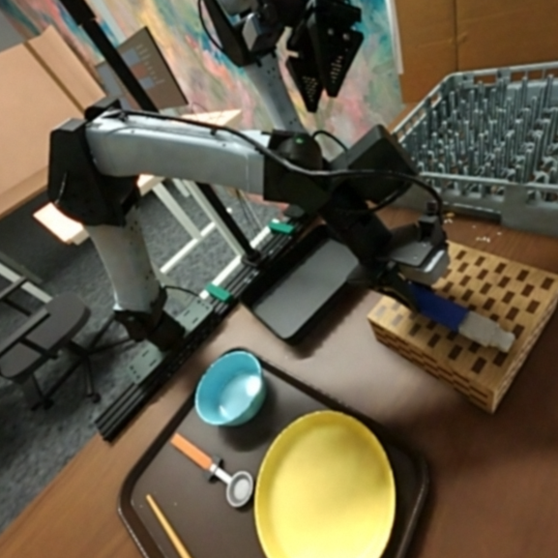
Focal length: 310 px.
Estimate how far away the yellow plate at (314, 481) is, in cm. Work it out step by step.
True size ≈ 18.2 cm
Edges: (256, 491), (394, 491)
Size in pixels = 394 - 256 = 138 px
Depth = focal length × true size / size in pixels = 310 × 18.2 / 138 = 40.9 cm
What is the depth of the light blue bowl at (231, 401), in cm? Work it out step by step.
True size ≈ 11.9 cm
Edges: (231, 354), (231, 425)
Size in pixels = 425 - 354 = 71 px
Depth = focal length × true size / size in pixels = 310 × 11.9 / 71 = 52.0 cm
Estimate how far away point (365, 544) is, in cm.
35.7
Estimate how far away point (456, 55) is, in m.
0.92
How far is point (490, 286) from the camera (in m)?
0.45
